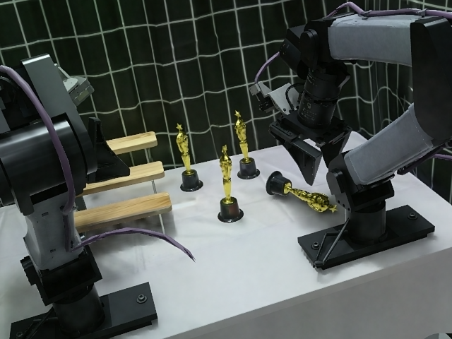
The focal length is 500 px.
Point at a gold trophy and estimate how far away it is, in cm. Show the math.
Location: (284, 184)
Edge pixels: (267, 179), (326, 209)
Apparent size = √((326 − 267)² + (209 − 179)²) = 66 px
Actual size ≈ 12.8 cm
Distance = focal length × actual size ÷ apparent size = 500 × 12.8 ÷ 66 = 97.0 cm
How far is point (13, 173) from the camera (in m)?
0.435
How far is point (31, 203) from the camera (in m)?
0.472
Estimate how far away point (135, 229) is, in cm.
68.9
